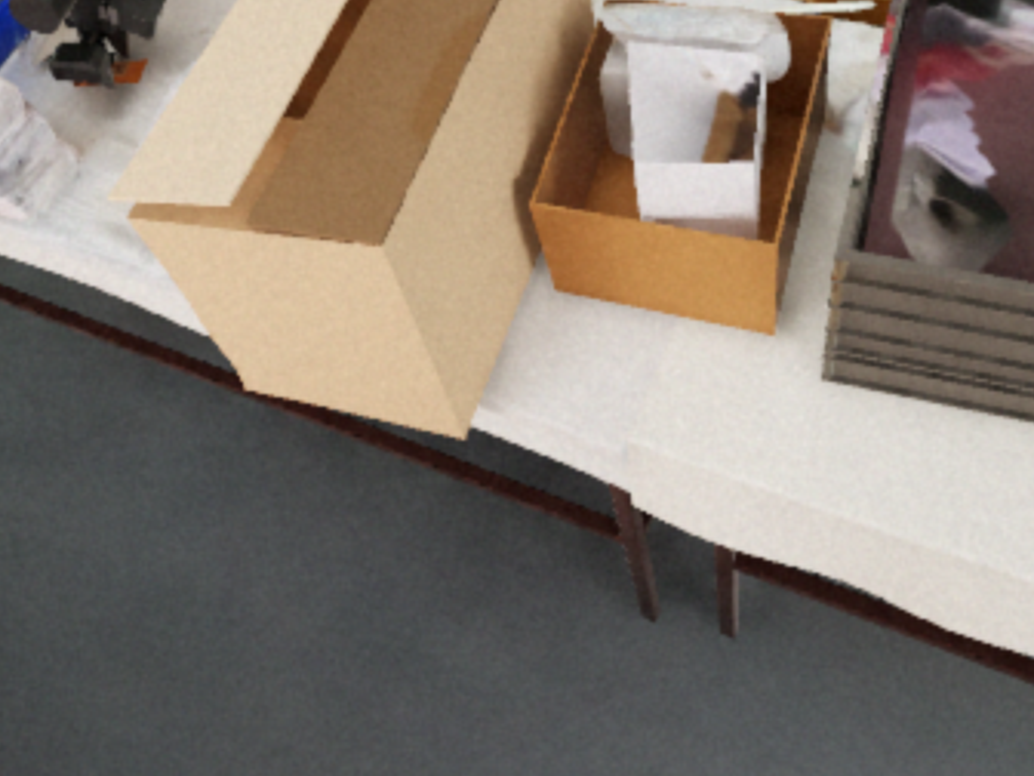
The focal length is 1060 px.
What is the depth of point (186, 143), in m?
0.858
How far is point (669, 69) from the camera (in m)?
0.986
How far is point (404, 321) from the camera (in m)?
0.869
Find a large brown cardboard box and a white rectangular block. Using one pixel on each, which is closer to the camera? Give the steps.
Large brown cardboard box: at (275, 158), depth ≈ 87.0 cm
White rectangular block: at (693, 90), depth ≈ 96.5 cm
Depths: 87.0 < 96.5
Closer: large brown cardboard box
